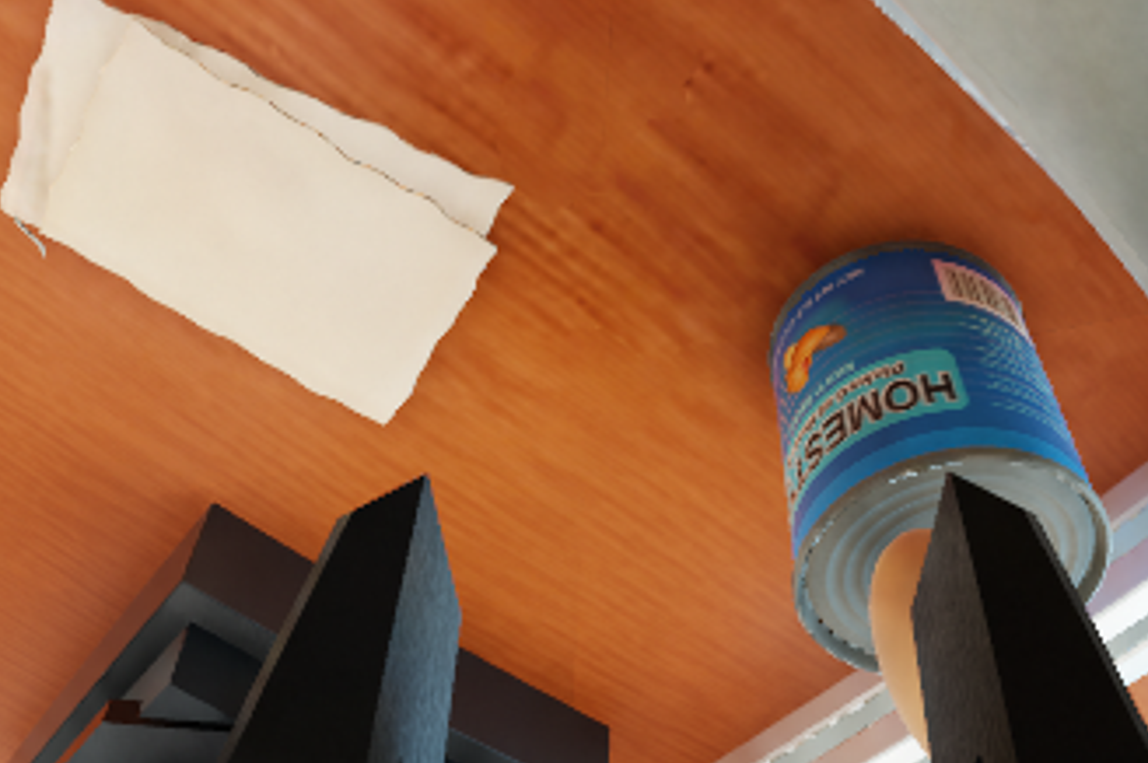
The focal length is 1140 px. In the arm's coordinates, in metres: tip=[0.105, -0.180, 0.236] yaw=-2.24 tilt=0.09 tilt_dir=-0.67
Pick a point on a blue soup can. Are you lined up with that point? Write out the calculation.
Blue soup can: at (894, 292)
Going straight down, the gripper lands at: (680, 48)
Error right in the image ~ 0.048 m
Error up in the image ~ -0.050 m
Image right, in the arm's axes = (cos(yaw), sin(yaw)) = (cos(-2.24), sin(-2.24)) = (-0.620, -0.784)
Image up, in the arm's axes = (-sin(yaw), cos(yaw)) = (0.784, -0.620)
Move = error right * image right + error up * image up = 0.048 * (-0.620, -0.784) + (-0.050) * (0.784, -0.620) = (-0.069, -0.007) m
New position = tip + move = (0.105, -0.180) + (-0.069, -0.007) = (0.036, -0.187) m
Length of the move = sqrt((-0.069)**2 + (-0.007)**2) = 0.069 m
Lined up (within 0.02 m)? 0.069 >= 0.02, so no
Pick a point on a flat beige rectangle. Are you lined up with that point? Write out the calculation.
Flat beige rectangle: at (190, 152)
Going straight down, the gripper lands at: (680, 48)
Error right in the image ~ -0.115 m
Error up in the image ~ -0.019 m
Image right, in the arm's axes = (cos(yaw), sin(yaw)) = (cos(-2.24), sin(-2.24)) = (-0.620, -0.784)
Image up, in the arm's axes = (-sin(yaw), cos(yaw)) = (0.784, -0.620)
Move = error right * image right + error up * image up = -0.115 * (-0.620, -0.784) + (-0.019) * (0.784, -0.620) = (0.056, 0.102) m
New position = tip + move = (0.105, -0.180) + (0.056, 0.102) = (0.161, -0.078) m
Length of the move = sqrt(0.056**2 + 0.102**2) = 0.116 m
Lined up (within 0.02 m)? 0.116 >= 0.02, so no
